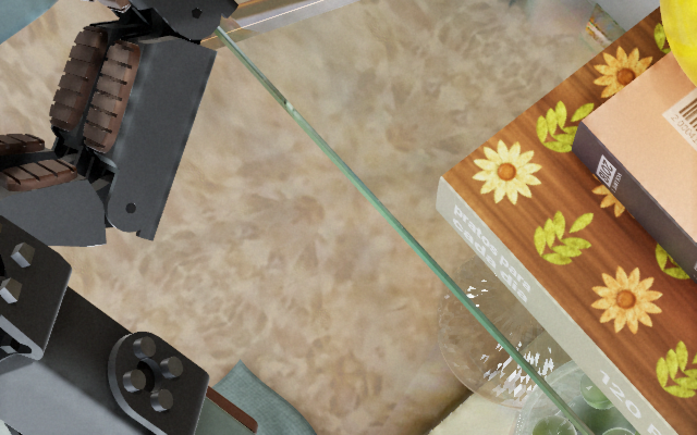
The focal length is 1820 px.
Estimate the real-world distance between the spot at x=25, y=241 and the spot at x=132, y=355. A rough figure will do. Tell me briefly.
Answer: I get 3 cm.
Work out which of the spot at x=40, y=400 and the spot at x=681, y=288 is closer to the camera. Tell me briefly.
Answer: The spot at x=40, y=400 is closer to the camera.
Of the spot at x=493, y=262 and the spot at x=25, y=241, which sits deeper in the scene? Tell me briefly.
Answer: The more distant is the spot at x=493, y=262.
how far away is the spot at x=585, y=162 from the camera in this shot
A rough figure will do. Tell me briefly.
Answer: Maybe 64 cm.
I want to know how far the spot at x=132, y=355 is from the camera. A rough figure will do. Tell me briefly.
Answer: Roughly 32 cm.
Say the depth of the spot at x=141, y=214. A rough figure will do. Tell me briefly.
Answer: I'd say 41 cm.
